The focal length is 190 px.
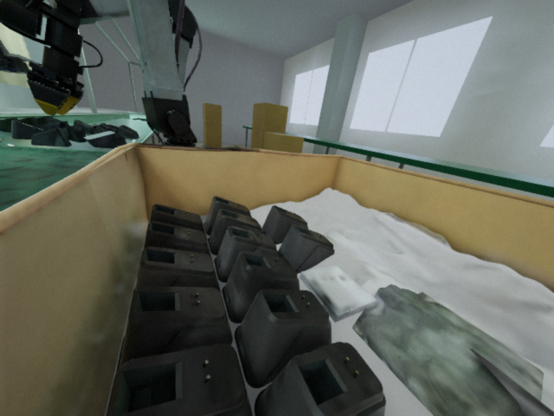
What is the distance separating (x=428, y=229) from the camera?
24.8cm

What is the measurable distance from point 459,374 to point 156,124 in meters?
0.494

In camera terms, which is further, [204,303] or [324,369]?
[204,303]

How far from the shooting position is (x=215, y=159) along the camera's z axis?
0.901 ft

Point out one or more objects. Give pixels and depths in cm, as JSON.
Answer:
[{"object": "wedge-shaped plastic housing", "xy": [106, 142], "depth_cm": 53.9}]

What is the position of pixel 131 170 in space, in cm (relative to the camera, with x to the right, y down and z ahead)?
(-16.5, -4.3, 21.2)

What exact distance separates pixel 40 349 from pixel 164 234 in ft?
0.351

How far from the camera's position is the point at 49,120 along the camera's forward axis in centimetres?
68.1

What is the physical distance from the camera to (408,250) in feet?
0.806

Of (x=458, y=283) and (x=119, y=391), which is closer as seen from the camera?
(x=119, y=391)

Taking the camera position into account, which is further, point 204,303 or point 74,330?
point 204,303

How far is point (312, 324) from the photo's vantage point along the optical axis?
123 millimetres

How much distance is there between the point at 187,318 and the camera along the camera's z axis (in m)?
0.112

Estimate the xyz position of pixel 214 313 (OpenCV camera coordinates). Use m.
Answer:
(-0.042, 0.070, 0.124)

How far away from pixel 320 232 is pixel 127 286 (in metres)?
0.235

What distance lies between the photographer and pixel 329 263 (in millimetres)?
210

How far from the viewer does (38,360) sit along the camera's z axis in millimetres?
71

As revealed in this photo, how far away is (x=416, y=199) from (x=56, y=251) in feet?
1.144
